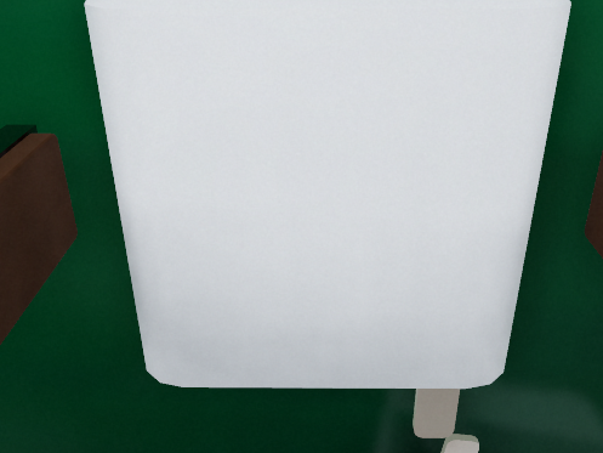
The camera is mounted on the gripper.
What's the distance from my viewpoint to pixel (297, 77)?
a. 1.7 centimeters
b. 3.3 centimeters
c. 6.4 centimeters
c. 6.4 centimeters
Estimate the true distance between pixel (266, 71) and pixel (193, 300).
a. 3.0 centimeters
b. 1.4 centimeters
a. 3.0 centimeters
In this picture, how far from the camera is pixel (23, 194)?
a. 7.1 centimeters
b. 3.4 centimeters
a. 7.1 centimeters
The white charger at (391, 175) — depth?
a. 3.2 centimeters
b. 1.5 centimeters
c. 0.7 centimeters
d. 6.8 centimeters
d. 6.8 centimeters
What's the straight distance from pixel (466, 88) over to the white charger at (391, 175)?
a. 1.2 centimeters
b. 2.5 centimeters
a. 1.2 centimeters
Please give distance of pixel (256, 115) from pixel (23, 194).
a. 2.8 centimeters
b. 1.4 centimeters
a. 2.8 centimeters
